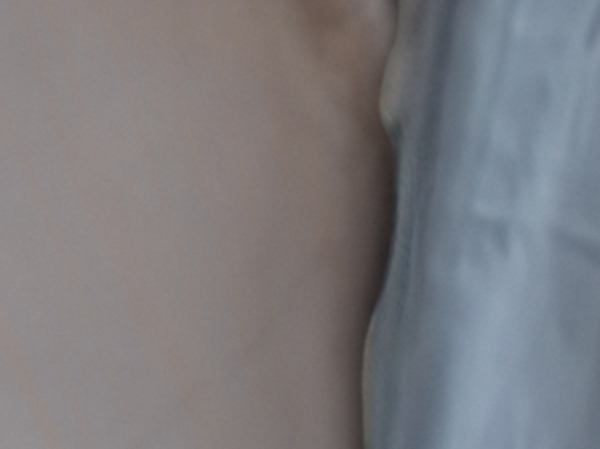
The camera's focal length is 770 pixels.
The estimated depth of the spot at column 31, row 11 from the camera is seventeen centimetres.
From the viewpoint of this photo, the spot at column 42, row 186 is eighteen centimetres away.
The image puts the spot at column 181, row 90 at a depth of nineteen centimetres.
The image puts the spot at column 149, row 195 at a depth of nineteen centimetres.
The camera is separated from the spot at column 495, row 184 by twenty-one centimetres.
From the viewpoint of this photo, the spot at column 448, row 37 is nineteen centimetres away.
Taking depth into account, the spot at column 516, row 232 and the spot at column 42, row 186 are twelve centimetres apart.
